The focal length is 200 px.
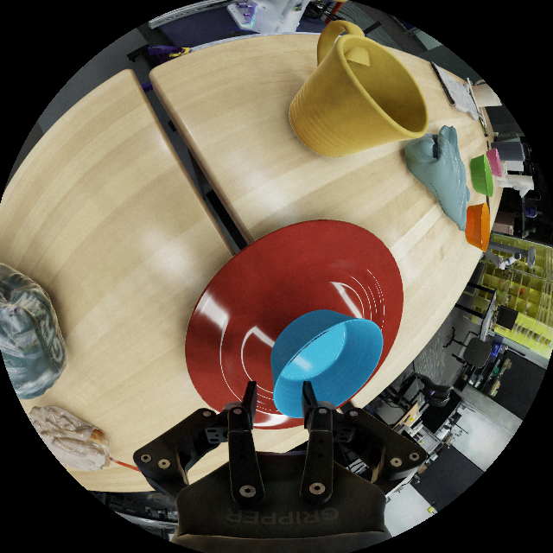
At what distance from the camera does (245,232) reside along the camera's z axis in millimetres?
163

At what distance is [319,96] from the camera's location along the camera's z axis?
0.092m

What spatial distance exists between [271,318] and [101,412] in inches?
10.98

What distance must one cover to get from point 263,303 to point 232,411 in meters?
0.096

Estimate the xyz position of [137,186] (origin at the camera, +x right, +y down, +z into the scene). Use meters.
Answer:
(-0.112, -0.073, 0.120)

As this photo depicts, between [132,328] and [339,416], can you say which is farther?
[132,328]

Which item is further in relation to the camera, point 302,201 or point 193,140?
point 302,201

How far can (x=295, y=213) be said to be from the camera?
17.0 cm

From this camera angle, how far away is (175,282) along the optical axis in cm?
15.1

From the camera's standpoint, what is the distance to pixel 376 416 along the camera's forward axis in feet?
4.330

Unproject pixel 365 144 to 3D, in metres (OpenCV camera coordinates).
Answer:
(0.068, -0.101, 0.116)

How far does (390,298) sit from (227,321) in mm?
188

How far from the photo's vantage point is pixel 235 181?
0.482 ft

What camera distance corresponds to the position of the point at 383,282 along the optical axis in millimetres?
199

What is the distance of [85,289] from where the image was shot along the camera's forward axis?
0.394 feet

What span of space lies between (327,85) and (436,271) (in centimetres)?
34.3

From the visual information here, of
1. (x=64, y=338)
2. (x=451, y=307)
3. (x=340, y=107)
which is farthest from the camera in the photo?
(x=451, y=307)
